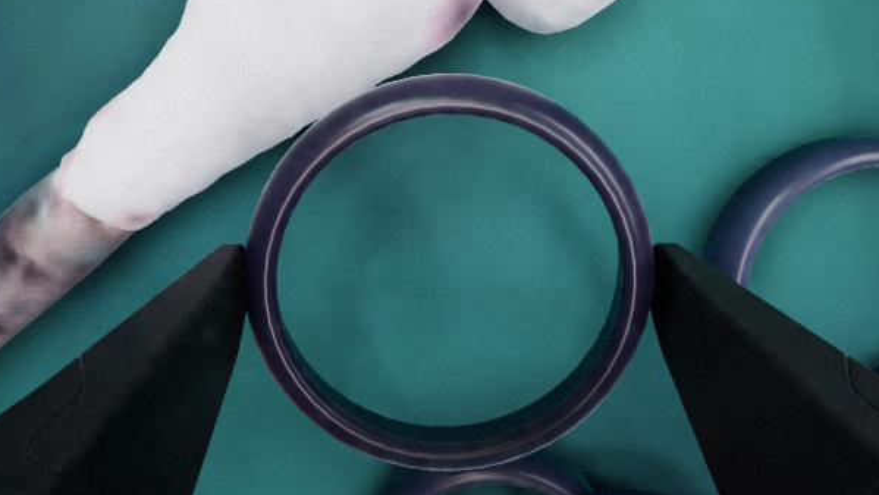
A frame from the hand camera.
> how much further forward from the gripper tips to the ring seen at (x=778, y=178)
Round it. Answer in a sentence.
Ignoring sideways offset, the ring seen at (x=778, y=178) is ahead of the fingertips along the approach axis by 4 cm.
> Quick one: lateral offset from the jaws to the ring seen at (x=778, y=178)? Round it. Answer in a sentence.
The lateral move that lines the hand up with the ring seen at (x=778, y=178) is 9 cm to the right.
